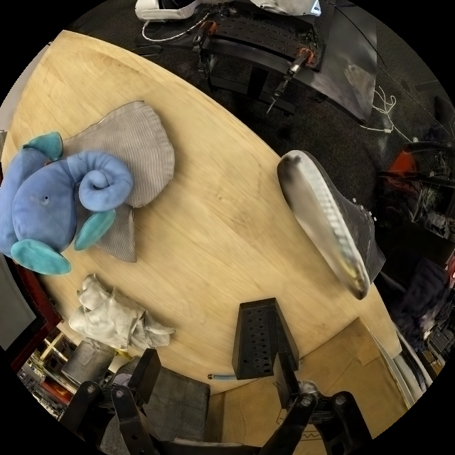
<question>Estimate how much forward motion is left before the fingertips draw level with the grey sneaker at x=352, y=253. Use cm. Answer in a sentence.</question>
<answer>For the fingertips to be even with the grey sneaker at x=352, y=253, the arm must advance 4.2 cm.</answer>
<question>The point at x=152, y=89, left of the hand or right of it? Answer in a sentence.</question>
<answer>With respect to the fingers, the point at x=152, y=89 is located on the left.</answer>
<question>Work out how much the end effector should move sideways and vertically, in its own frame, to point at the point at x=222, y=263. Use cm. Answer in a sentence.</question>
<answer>The sideways and vertical offset from the gripper's axis to the point at x=222, y=263 is 0.1 cm right and 2.2 cm up.</answer>
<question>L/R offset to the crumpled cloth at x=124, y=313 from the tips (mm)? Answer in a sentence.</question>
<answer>Measured sideways from the fingers, the position of the crumpled cloth at x=124, y=313 is 161 mm left.</answer>
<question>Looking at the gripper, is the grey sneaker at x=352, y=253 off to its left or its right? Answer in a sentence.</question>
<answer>Relative to the end effector, the grey sneaker at x=352, y=253 falls on the right.</answer>
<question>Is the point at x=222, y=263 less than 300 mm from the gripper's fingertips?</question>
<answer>yes</answer>
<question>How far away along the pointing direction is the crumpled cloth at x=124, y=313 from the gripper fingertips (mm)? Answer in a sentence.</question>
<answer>Looking down the gripper's axis, the fingertips are behind the crumpled cloth at x=124, y=313 by 117 mm.</answer>
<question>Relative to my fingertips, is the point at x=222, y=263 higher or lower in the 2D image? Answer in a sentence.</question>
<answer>In the 2D image, the point at x=222, y=263 appears higher than the fingertips.</answer>
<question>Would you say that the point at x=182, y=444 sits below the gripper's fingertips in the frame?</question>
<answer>Yes.</answer>
